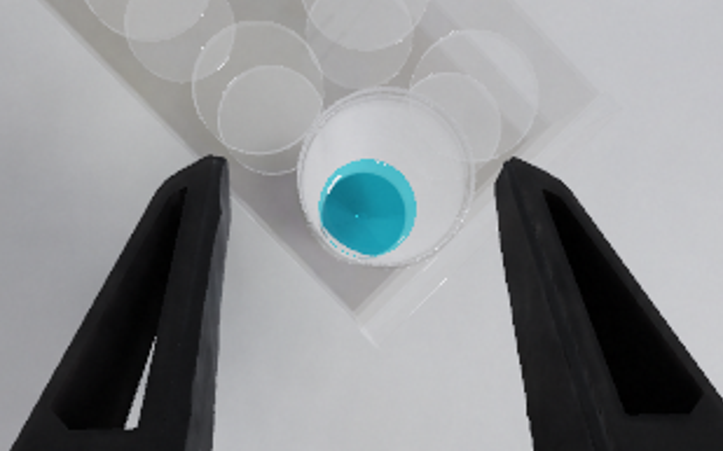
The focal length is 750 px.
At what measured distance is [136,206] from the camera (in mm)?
249

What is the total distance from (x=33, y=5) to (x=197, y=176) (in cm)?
17.3

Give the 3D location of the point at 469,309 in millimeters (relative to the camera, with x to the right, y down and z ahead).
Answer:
(36, 29, 251)

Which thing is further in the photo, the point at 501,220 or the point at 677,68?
the point at 677,68

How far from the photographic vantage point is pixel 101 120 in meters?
0.25

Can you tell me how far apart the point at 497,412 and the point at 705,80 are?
5.17 inches

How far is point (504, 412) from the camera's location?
0.820ft

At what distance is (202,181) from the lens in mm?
111

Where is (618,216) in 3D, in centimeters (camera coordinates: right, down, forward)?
(8.7, -0.2, 25.5)

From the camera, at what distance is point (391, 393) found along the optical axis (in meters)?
0.25

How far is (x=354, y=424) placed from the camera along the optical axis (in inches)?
9.76

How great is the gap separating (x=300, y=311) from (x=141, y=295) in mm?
151

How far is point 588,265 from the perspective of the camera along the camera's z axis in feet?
0.34

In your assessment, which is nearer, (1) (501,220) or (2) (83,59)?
(1) (501,220)

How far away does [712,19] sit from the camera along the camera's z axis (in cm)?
26.0

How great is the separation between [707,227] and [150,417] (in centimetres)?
22.9

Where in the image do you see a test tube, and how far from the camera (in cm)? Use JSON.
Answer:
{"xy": [389, 176], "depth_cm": 20.3}
